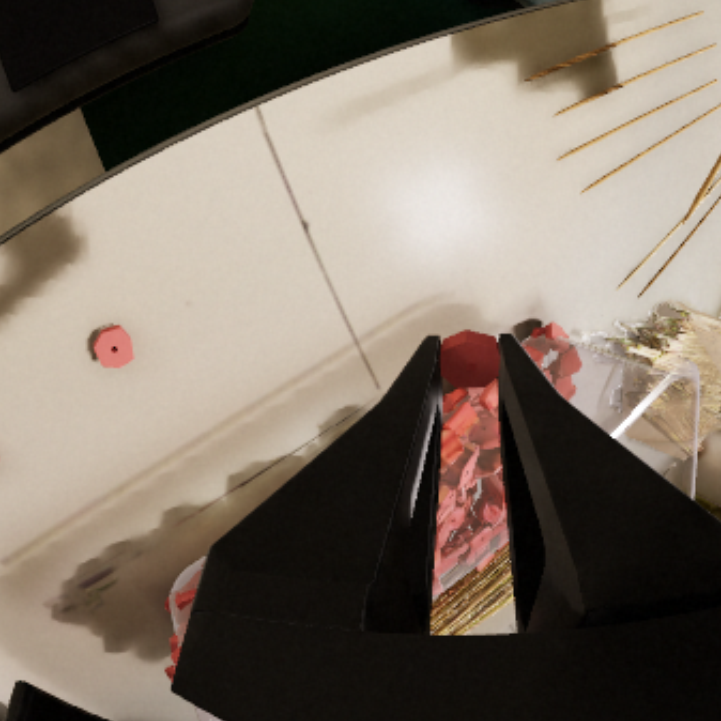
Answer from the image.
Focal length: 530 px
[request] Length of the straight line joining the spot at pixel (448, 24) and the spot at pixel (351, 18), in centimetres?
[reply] around 21.5 centimetres
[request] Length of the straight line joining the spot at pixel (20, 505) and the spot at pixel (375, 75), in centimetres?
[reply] around 22.1 centimetres
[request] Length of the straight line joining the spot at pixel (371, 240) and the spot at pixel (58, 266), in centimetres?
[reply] around 12.1 centimetres
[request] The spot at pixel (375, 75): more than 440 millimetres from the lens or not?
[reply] no
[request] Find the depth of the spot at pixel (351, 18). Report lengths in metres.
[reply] around 0.798 metres
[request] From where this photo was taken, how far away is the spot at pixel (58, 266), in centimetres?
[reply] around 15.8 centimetres
